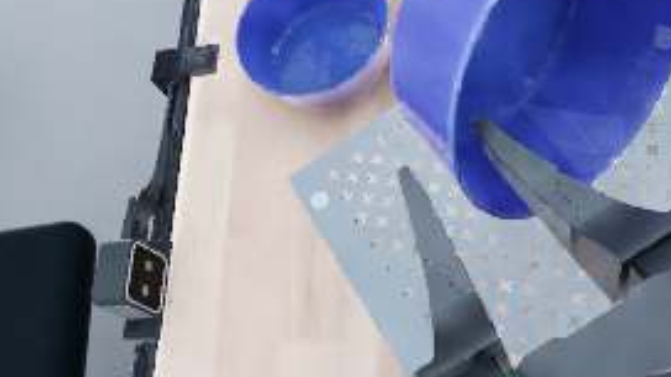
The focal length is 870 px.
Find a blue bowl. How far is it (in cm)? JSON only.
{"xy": [329, 55], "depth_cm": 66.7}
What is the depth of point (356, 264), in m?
0.444
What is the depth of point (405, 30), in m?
0.291
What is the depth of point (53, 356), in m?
1.037
